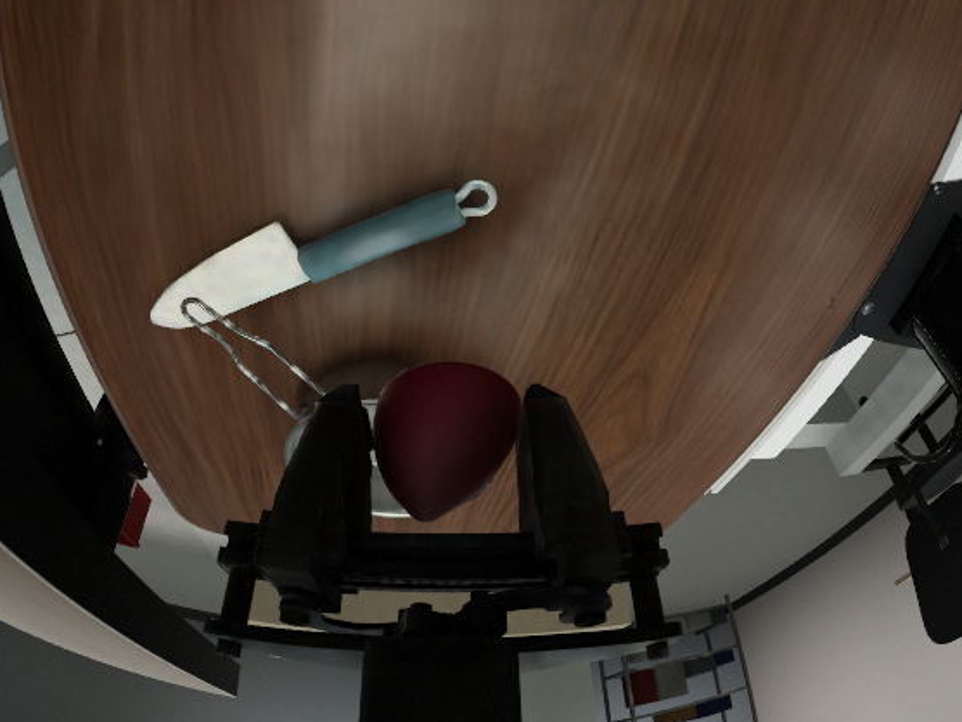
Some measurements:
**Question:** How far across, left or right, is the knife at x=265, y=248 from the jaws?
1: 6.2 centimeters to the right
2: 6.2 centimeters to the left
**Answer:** 2: 6.2 centimeters to the left

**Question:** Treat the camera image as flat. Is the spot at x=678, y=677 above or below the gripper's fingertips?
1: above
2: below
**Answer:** 2: below

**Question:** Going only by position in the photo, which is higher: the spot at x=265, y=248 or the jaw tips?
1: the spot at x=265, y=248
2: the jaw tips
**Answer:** 1: the spot at x=265, y=248

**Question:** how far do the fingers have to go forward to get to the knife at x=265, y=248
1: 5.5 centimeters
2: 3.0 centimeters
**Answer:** 1: 5.5 centimeters

